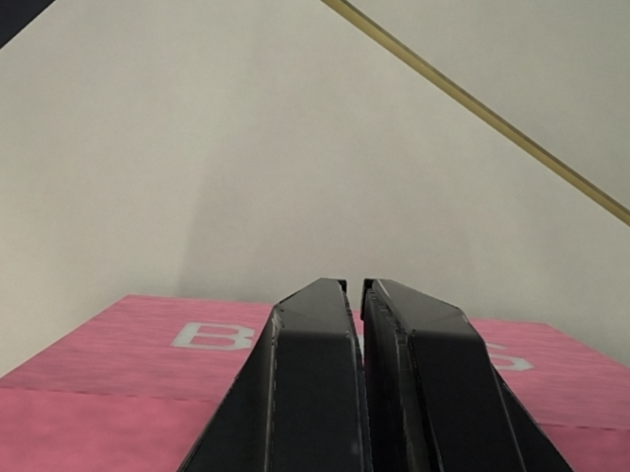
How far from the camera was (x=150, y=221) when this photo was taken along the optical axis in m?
0.230

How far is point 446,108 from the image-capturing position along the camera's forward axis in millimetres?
247

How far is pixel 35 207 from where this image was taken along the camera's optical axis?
229 mm

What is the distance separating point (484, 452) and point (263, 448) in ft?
0.058

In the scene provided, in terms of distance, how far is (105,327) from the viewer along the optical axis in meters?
0.154

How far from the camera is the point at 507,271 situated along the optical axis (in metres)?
0.232

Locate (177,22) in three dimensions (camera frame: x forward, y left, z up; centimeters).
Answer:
(24.9, 4.3, 6.7)

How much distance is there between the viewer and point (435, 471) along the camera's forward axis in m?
0.059

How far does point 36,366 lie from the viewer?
12.0cm

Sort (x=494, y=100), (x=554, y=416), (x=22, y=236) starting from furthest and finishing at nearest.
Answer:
(x=494, y=100) → (x=22, y=236) → (x=554, y=416)

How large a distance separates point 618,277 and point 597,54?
72 millimetres

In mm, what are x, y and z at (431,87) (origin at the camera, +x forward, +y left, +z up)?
(249, -36, 46)

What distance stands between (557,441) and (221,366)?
51mm

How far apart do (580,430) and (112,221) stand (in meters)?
0.154

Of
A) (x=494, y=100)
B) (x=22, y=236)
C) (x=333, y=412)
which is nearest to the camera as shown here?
(x=333, y=412)

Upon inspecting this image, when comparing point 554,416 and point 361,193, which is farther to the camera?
point 361,193

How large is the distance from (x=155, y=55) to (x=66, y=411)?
15.9cm

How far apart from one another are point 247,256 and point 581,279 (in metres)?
0.095

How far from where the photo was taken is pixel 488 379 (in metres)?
0.069

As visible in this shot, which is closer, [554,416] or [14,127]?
[554,416]

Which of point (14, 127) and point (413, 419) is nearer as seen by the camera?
point (413, 419)

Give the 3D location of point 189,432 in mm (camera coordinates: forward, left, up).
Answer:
(109, 17, -26)

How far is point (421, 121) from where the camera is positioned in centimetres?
24.5
